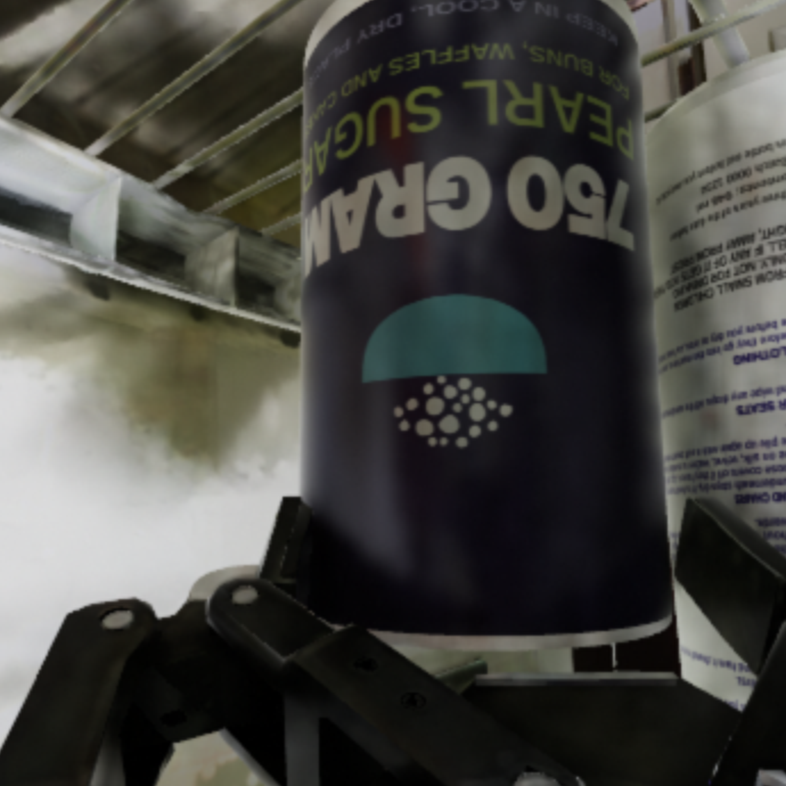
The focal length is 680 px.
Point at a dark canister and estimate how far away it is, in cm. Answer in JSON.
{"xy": [484, 525], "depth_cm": 12.0}
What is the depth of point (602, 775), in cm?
8.0
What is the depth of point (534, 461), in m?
0.122
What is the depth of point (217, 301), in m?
0.256
